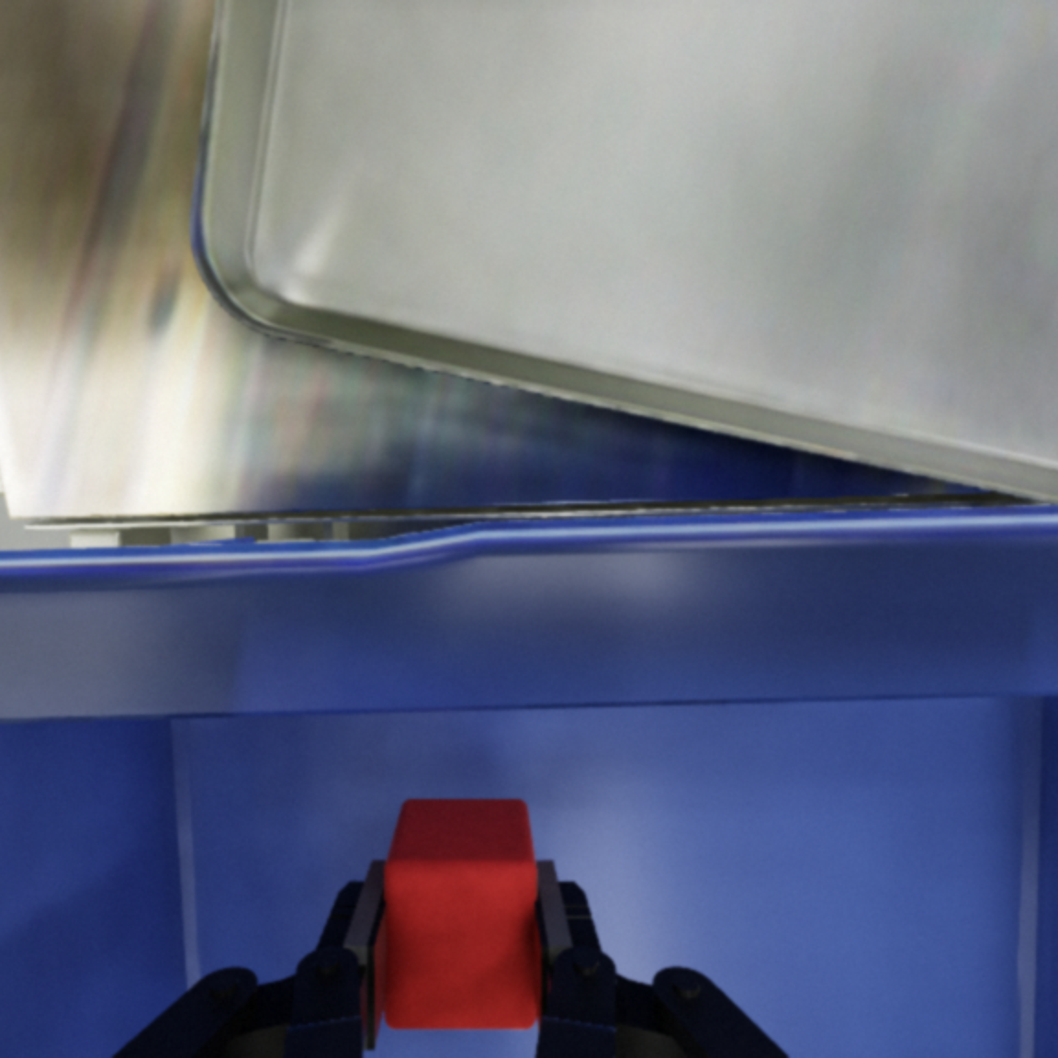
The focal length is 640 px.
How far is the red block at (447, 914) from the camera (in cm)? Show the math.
Physical size ~ 3.4 cm
Opposite edges: (386, 914), (534, 914)
Size in the image = 534 - 386 = 148 px
Distance = focal length * physical size / size in the image = 640 * 3.4 / 148 = 14.7 cm
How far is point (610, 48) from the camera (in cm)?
20.0
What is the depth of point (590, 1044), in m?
0.102
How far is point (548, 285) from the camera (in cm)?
21.4
